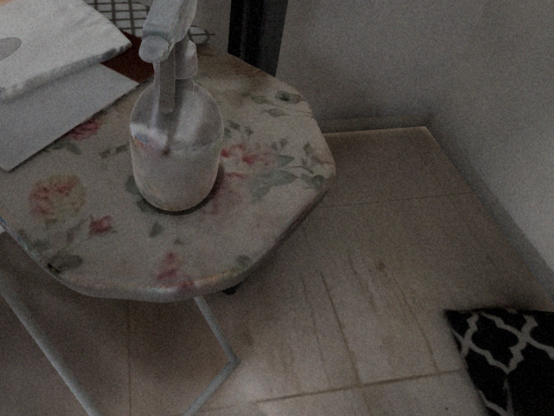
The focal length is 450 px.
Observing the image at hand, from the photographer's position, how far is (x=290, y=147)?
0.494m

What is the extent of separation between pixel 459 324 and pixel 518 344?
0.543 ft

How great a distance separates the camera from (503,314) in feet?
4.882

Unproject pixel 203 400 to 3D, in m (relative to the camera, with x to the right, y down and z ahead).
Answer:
(-0.192, 0.478, 1.163)

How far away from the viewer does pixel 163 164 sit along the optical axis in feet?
1.111

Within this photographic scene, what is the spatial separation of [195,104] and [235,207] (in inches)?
4.95

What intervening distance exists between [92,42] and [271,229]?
14.10 inches

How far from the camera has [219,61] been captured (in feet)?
1.915

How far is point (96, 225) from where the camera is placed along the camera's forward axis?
0.397 metres

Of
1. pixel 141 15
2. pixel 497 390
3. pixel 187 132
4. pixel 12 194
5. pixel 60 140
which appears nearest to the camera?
pixel 187 132

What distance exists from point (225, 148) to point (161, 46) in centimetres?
23.8

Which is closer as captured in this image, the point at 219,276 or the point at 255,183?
the point at 219,276

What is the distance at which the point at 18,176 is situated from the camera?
1.374ft

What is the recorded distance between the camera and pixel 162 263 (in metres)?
0.383

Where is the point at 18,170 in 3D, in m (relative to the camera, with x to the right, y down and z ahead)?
(-0.262, -0.038, 0.424)

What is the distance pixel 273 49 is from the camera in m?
1.132

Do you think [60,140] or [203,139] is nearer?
[203,139]
